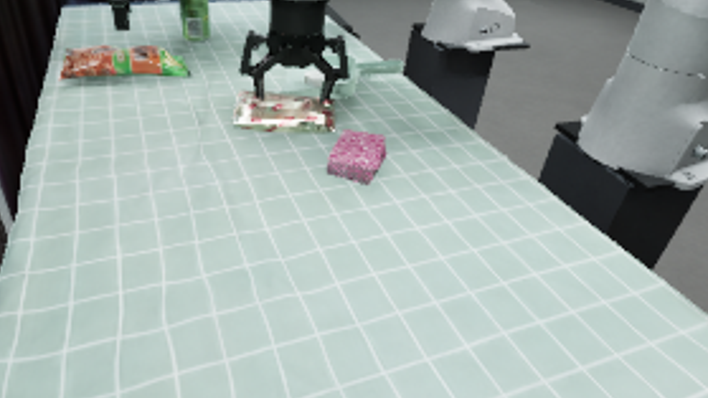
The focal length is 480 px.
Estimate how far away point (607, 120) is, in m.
0.66
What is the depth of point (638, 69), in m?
0.61
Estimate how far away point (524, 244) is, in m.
0.52
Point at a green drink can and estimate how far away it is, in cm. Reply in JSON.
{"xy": [194, 3], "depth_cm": 93.5}
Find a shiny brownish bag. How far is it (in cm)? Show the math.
Pixel: (244, 115)
Edges: (236, 109), (334, 117)
Apparent span = √((334 - 236)² + (117 - 109)²) = 98 px
Real span ≈ 14.1 cm
Depth = focal length · real span / apparent span = 480 · 14.1 / 98 = 69.1 cm
